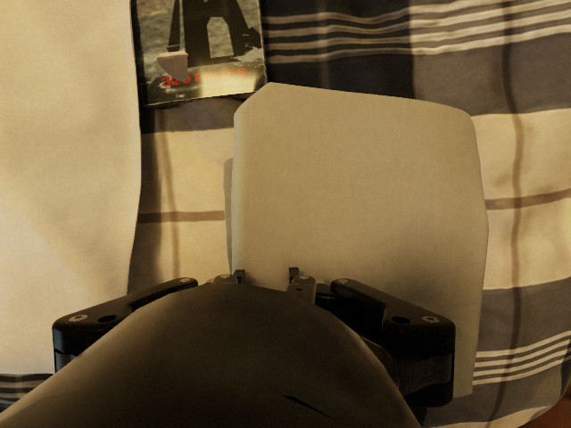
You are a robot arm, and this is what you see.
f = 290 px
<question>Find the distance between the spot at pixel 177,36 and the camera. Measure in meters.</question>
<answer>Its depth is about 0.233 meters.</answer>
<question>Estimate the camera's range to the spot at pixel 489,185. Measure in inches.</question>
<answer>Estimated at 9.1 inches.</answer>
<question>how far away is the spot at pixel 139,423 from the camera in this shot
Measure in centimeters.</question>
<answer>2.2 centimeters or so.</answer>
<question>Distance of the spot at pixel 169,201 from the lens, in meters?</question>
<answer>Approximately 0.260 meters.</answer>
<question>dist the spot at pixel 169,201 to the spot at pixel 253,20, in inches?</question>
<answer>Just about 6.5 inches.</answer>
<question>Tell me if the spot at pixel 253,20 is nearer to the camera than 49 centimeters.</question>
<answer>yep</answer>
